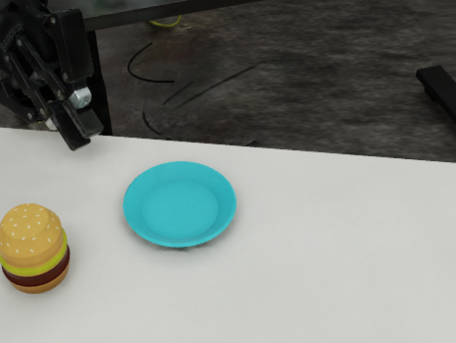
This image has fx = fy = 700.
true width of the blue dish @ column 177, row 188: 9 cm
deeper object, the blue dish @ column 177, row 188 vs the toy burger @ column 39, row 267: The blue dish
